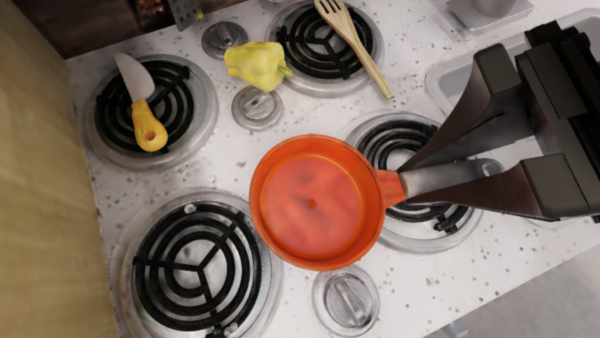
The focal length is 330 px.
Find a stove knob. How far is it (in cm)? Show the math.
Pixel: (349, 306)
Endpoints: (323, 301), (372, 301)
Size in the image = 372 − 323 = 49 px
Physical size ≈ 3.7 cm
Distance from the camera = focal length × physical size / size in the image = 330 × 3.7 / 49 = 24.9 cm
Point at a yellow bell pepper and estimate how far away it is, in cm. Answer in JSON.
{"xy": [261, 63], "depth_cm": 30.6}
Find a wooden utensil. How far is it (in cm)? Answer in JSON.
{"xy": [345, 32], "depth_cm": 35.9}
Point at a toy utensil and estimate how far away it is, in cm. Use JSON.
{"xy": [156, 133], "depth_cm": 29.4}
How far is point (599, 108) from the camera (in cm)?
10.8
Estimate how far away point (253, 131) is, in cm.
33.4
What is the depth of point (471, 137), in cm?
17.5
